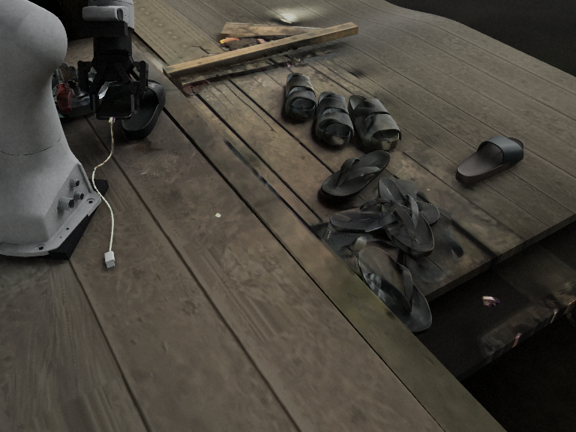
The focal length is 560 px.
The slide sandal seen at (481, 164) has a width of 9 centimetres.
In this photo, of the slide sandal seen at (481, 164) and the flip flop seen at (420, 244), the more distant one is the slide sandal.
